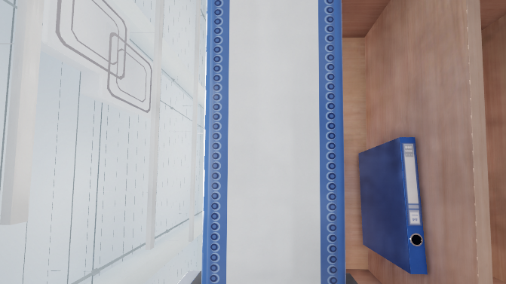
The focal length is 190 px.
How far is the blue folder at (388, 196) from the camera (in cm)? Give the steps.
Actual size ≈ 31.3 cm
Edge pixels: (384, 143), (395, 264)
Size in pixels = √((395 − 384)² + (264 − 143)²) = 121 px
Distance from the camera = focal length × actual size / size in pixels = 190 × 31.3 / 121 = 49.1 cm
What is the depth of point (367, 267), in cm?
68.3
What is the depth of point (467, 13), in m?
0.344
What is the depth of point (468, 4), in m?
0.344
